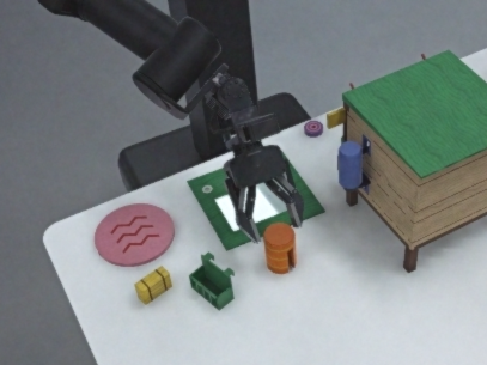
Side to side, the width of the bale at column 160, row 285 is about 3.7 cm.
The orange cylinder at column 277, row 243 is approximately 4.7 cm in width.
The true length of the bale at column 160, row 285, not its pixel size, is 5.7 cm.
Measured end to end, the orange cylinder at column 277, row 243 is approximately 8.0 cm.
